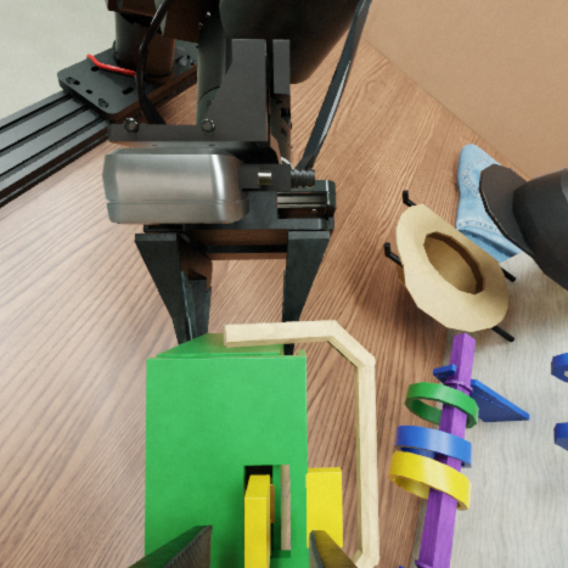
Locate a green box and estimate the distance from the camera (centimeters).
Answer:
(224, 412), 12.0 centimeters

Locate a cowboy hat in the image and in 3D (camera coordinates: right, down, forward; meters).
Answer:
[427,248], at (0.186, -0.046, 0.407)

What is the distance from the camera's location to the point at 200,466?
0.392 ft

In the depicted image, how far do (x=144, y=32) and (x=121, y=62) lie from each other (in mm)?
58

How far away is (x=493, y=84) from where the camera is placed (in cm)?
68.0

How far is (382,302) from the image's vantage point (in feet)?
1.462

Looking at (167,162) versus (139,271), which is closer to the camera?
(167,162)

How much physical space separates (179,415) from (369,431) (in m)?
0.085

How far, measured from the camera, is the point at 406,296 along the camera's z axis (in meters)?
0.467

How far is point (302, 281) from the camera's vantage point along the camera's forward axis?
0.526 feet

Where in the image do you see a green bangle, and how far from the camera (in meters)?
[470,404], 0.272 meters

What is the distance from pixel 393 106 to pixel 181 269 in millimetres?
684

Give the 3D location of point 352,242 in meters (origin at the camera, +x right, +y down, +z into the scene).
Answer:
(0.103, -0.061, 0.469)

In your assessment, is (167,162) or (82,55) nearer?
(167,162)

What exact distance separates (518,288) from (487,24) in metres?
0.577

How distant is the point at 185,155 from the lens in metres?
0.098

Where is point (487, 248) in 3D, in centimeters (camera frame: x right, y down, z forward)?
(37.3, -6.6, 57.4)

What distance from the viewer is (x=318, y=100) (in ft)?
1.885

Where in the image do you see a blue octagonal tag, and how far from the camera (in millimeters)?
(567, 364), 223 millimeters

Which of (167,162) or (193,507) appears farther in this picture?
(193,507)

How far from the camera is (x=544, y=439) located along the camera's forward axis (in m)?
0.274
